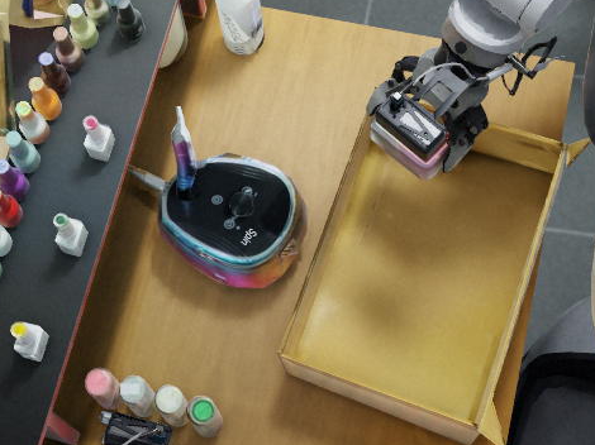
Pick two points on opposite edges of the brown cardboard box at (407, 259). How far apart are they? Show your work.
Actual size ≈ 22.9 cm
Endpoints: (320, 237), (525, 291)
Size in pixels = sqrt((525 - 320)^2 + (291 - 237)^2) = 212 px
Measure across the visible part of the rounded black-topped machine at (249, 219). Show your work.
Actual size ≈ 17.4 cm
Endpoints: (159, 230), (307, 213)
Size in pixels = sqrt((307 - 159)^2 + (230 - 213)^2) = 149 px
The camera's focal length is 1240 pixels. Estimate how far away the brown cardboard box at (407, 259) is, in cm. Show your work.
Depth = focal length * actual size / size in pixels = 1240 * 22.9 / 212 = 133.9 cm
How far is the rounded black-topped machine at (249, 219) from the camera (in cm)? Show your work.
Depth = focal length * actual size / size in pixels = 1240 * 17.4 / 149 = 144.8 cm
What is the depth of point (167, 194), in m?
1.46
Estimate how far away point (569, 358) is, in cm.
185.9
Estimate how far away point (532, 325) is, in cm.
220.0
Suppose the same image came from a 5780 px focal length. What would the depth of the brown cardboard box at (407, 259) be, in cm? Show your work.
Depth = focal length * actual size / size in pixels = 5780 * 22.9 / 212 = 624.3 cm
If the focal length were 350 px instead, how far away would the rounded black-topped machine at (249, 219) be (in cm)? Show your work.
Depth = focal length * actual size / size in pixels = 350 * 17.4 / 149 = 40.9 cm
